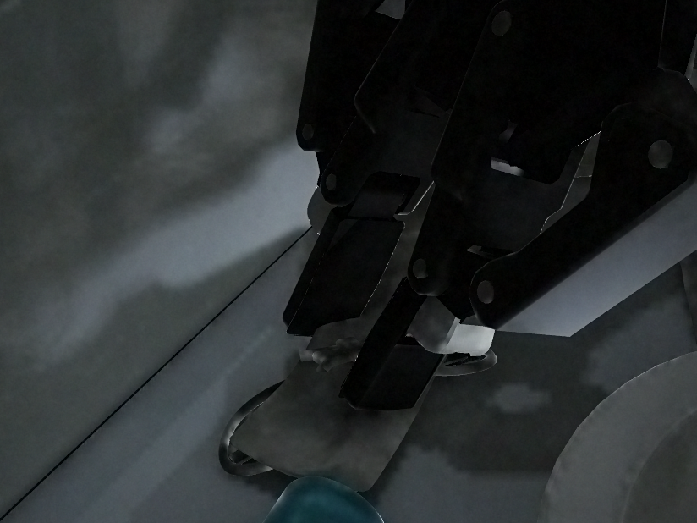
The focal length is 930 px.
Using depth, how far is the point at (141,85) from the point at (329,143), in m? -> 0.054m.
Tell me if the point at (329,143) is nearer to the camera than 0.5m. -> Yes.
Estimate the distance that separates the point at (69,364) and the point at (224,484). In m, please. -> 0.050m.
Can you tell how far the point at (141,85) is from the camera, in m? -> 0.226m.
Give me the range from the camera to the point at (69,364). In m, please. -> 0.235m.
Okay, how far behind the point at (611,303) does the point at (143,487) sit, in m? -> 0.036m.
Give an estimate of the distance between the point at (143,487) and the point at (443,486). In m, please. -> 0.077m.
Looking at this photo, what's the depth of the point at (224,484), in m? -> 0.239m.
